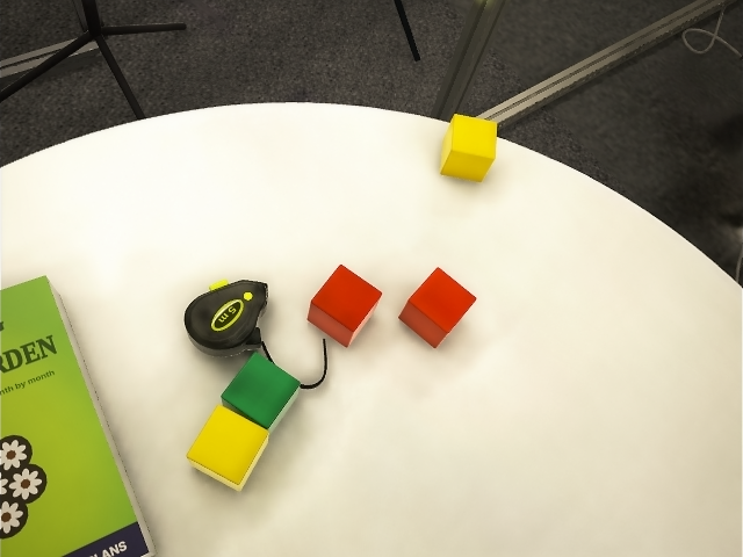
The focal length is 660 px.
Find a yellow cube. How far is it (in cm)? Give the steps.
Position in the image: (471, 139)
Opposite edges: (463, 178), (475, 118)
Apparent size = sqrt((475 - 463)**2 + (178 - 118)**2) = 61 px
Actual size ~ 6.7 cm
Distance = focal length * actual size / apparent size = 660 * 6.7 / 61 = 72.5 cm
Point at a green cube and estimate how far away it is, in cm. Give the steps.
Position in the image: (245, 393)
Opposite edges: (235, 376), (286, 410)
Apparent size = sqrt((286 - 235)**2 + (410 - 376)**2) = 61 px
Actual size ~ 5.5 cm
Distance = focal length * actual size / apparent size = 660 * 5.5 / 61 = 59.5 cm
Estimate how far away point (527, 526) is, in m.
0.608
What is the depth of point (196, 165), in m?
0.704
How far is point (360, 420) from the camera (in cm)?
62.2
